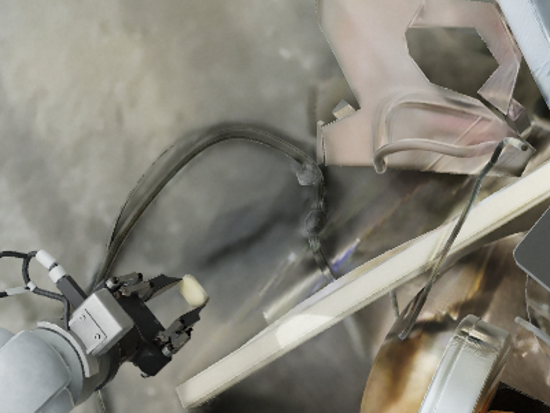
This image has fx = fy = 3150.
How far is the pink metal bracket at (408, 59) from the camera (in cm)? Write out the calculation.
Real span: about 17.2 cm
Endpoints: (337, 59), (522, 59)
Span in the image = 522 - 337 = 185 px
Distance from the camera = focal length * real span / span in the image = 3150 * 17.2 / 185 = 292.9 cm
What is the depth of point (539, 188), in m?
2.588
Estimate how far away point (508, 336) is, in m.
2.587
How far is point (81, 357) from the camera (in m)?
2.630
